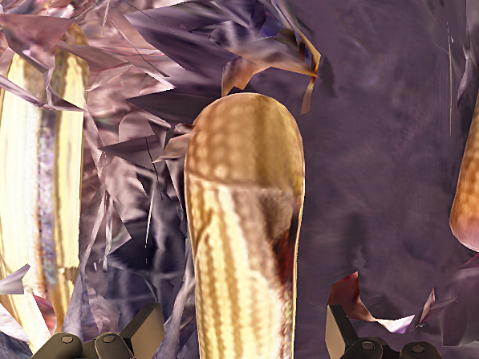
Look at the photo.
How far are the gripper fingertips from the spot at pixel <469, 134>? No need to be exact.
roughly 7 in
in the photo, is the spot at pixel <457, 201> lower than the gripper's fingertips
no
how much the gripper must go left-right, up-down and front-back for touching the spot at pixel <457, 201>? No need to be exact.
right by 5 in, up by 2 in and forward by 1 in
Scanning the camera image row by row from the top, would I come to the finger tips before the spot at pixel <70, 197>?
no
